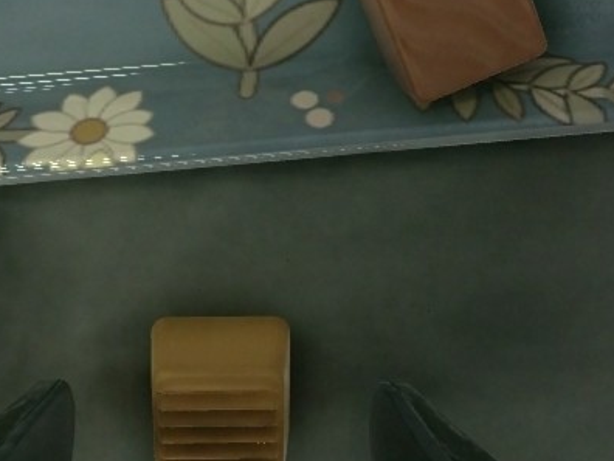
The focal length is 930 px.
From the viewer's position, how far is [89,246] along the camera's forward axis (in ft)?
0.495

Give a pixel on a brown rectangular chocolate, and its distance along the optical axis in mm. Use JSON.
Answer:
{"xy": [430, 27], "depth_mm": 118}

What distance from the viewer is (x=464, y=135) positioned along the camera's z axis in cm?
12.6

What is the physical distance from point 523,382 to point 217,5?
3.32 inches

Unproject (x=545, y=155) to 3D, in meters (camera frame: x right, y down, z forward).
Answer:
(0.038, -0.012, 0.149)

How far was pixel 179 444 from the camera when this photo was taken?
14.8 cm

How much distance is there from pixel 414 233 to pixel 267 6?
4.5cm

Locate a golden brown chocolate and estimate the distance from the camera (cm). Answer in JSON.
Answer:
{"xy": [211, 360], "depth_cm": 14.6}

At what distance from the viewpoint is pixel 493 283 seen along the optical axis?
6.21 inches

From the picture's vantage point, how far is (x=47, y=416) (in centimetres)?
12.7

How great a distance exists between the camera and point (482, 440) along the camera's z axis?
0.557ft

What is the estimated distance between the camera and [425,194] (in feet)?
0.495

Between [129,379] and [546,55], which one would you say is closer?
[546,55]

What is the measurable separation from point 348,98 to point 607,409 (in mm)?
78

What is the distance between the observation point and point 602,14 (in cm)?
13.5

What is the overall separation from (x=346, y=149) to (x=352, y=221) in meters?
0.027

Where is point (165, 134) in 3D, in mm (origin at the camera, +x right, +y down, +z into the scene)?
(-19, -13, 127)
